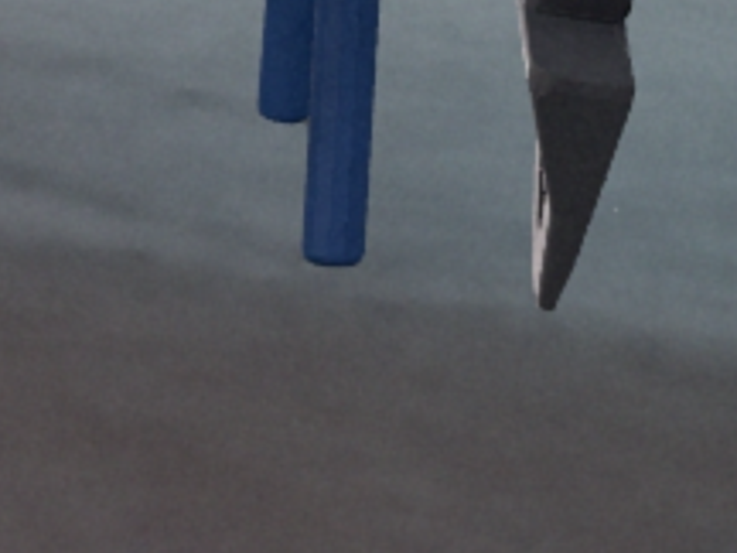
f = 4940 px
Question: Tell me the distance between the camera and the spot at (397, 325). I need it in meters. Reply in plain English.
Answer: The camera is 2.66 m from the spot at (397, 325).

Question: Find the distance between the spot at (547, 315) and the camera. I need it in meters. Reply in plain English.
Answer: The camera is 2.75 m from the spot at (547, 315).

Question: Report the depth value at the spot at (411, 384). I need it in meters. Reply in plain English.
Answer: Close to 2.55 m.

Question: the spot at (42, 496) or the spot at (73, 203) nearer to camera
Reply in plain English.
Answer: It's the spot at (42, 496).

